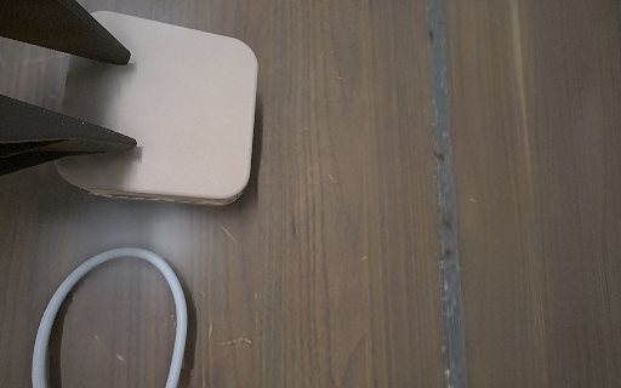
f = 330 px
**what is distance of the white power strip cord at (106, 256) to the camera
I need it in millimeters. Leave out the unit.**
198

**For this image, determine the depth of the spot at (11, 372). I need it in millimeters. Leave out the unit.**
186

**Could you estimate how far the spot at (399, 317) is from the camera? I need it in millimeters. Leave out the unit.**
260

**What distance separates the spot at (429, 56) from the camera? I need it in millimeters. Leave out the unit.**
300

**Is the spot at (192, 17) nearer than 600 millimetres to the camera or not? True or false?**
true

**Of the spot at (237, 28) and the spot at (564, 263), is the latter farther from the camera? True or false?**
true

